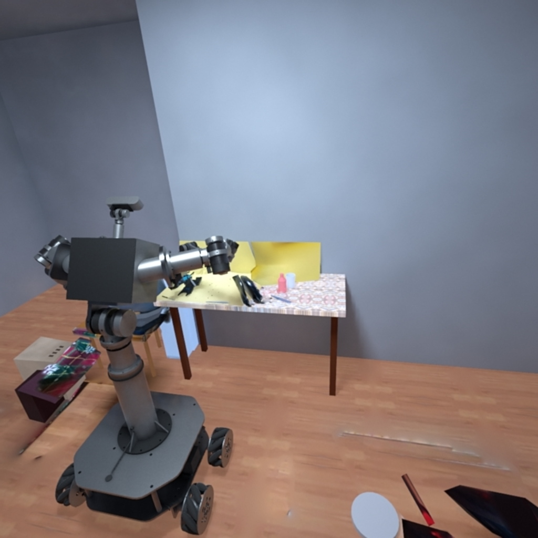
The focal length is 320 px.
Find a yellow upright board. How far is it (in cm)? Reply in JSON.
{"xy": [268, 257], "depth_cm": 220.1}
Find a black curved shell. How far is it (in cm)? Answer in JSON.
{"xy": [243, 286], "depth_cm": 196.9}
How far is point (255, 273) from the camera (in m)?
2.21
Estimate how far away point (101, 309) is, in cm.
128.6
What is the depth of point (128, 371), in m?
1.34
